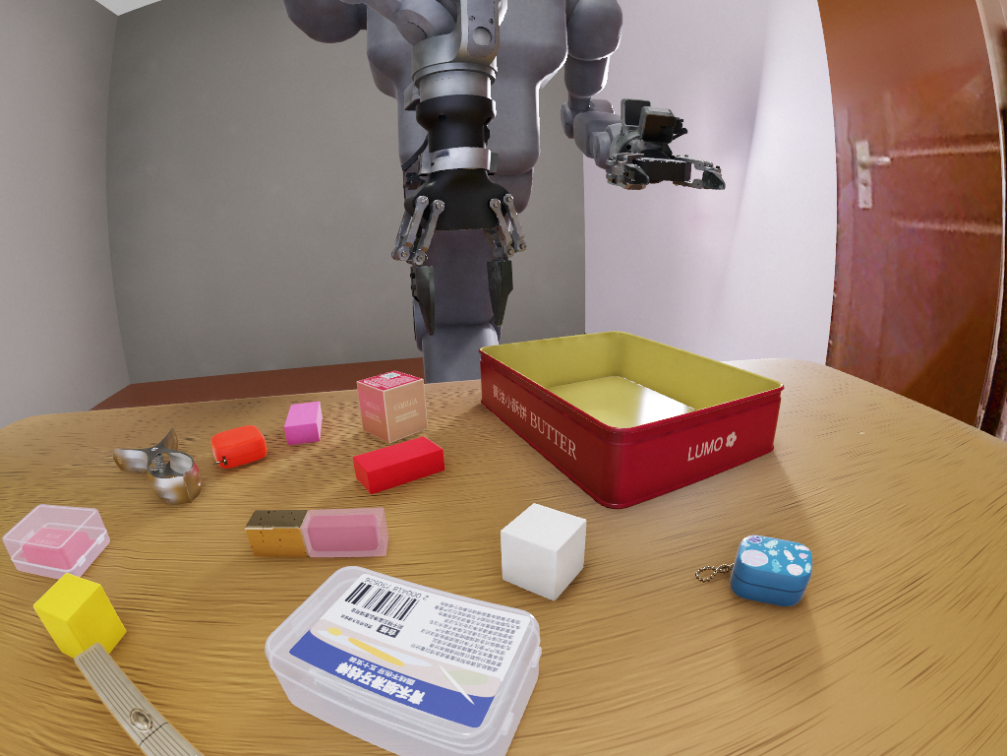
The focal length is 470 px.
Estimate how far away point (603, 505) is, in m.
0.29
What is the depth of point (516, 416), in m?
0.40
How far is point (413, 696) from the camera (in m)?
0.12
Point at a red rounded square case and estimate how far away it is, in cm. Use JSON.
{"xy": [242, 446], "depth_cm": 34.2}
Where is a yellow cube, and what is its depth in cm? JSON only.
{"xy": [66, 601], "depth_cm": 13.5}
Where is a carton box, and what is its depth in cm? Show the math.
Location: (404, 395)
Opposite edges: (360, 411), (425, 402)
Size in the image = √((425 − 360)² + (411 − 402)²) = 66 px
True size ≈ 5.9 cm
Depth = focal length × true size / size in the image = 470 × 5.9 / 66 = 42.0 cm
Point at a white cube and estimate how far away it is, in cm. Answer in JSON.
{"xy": [534, 540], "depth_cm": 20.8}
